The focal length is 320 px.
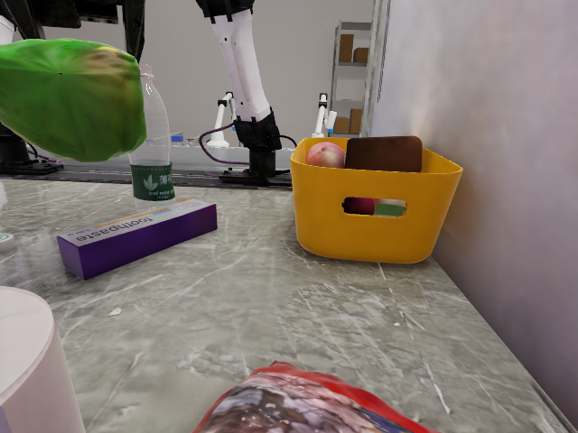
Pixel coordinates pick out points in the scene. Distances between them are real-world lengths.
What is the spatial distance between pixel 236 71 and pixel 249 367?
54.8 cm

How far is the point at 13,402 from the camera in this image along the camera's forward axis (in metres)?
0.099

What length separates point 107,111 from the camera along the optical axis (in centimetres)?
26.1

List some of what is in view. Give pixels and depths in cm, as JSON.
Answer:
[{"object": "yellow bin", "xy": [316, 187], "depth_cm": 36.4}, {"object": "green leafy vegetable", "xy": [67, 87], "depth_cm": 24.0}]

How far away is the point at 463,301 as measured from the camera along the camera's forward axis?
32.7cm

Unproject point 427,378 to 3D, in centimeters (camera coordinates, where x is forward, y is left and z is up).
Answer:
(23.4, -10.1, -11.9)

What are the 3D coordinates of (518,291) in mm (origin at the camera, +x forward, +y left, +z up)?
(296, -213, -70)

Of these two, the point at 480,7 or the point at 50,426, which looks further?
the point at 480,7

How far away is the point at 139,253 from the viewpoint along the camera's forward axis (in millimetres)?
385

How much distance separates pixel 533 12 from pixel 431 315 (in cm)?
29.6

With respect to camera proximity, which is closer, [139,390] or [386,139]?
[139,390]

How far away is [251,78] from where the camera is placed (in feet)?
2.063

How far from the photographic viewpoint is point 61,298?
31.1cm

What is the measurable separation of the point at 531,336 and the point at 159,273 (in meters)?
0.368

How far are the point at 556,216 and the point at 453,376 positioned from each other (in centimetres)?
15.2

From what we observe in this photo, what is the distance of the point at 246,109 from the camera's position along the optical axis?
2.164ft

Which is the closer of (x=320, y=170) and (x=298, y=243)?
(x=320, y=170)

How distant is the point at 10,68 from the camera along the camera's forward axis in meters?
0.223
